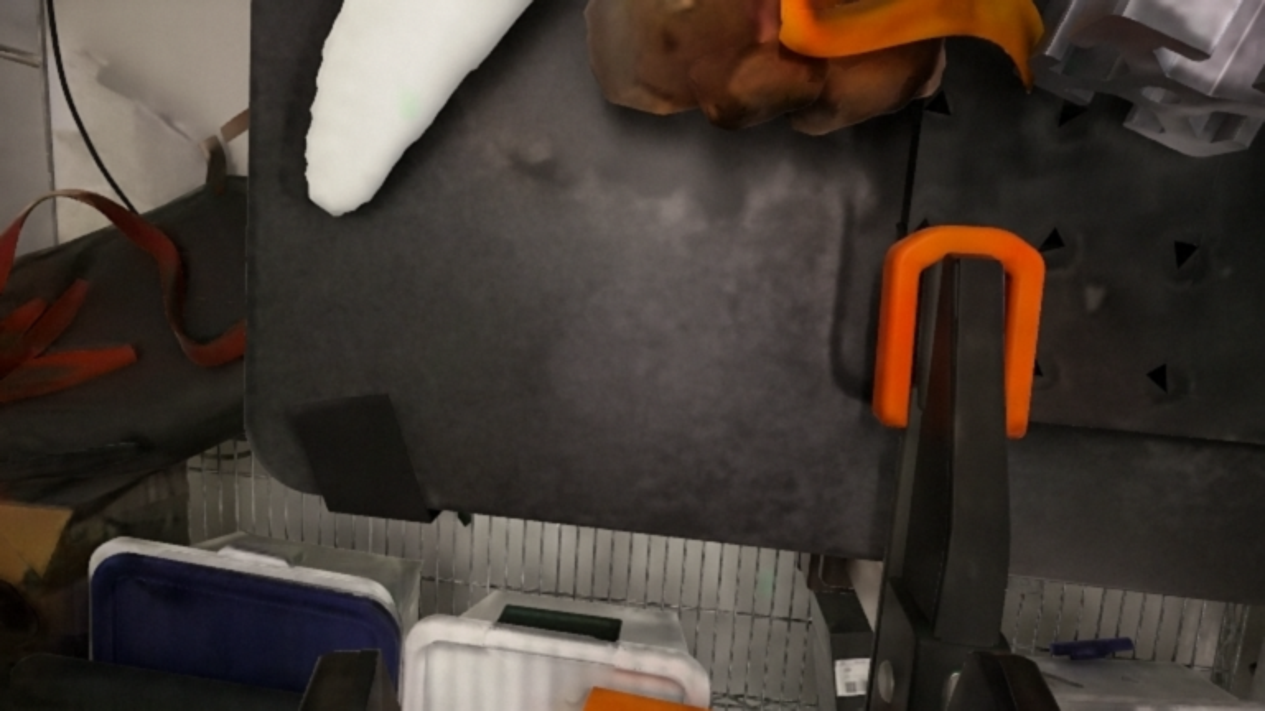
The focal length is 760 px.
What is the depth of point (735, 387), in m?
0.18
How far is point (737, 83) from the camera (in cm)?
13.6
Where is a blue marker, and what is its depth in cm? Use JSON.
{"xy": [1099, 650], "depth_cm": 79.1}
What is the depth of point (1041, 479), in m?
0.17
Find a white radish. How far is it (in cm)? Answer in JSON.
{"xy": [366, 74], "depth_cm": 15.8}
